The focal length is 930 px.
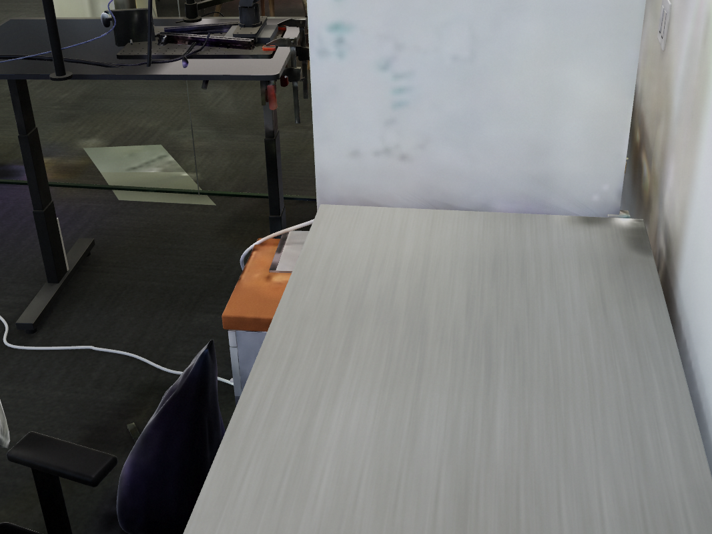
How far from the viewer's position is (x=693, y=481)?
4.458ft

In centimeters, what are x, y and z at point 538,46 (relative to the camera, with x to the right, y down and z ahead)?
(38.6, -46.7, 197.1)

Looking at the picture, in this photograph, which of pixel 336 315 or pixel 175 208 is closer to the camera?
pixel 336 315

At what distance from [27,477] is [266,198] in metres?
1.779

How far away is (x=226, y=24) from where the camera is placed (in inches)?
111.46

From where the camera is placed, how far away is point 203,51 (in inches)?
105.33

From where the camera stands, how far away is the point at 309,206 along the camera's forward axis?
3.863 m

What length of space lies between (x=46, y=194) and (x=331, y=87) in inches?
57.41

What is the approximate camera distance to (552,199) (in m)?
2.135

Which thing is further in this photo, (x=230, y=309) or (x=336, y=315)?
(x=230, y=309)

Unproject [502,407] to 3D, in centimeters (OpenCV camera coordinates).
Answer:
(23.9, 22.9, 151.6)

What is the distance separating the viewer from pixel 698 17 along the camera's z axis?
1.854 m

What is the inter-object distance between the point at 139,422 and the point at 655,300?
1522 millimetres

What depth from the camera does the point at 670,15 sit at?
221.8 cm

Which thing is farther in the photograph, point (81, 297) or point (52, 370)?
point (81, 297)

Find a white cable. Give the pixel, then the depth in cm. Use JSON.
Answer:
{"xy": [5, 324], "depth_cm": 309.9}

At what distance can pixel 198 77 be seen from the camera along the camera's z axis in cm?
253.5

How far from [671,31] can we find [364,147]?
2.539ft
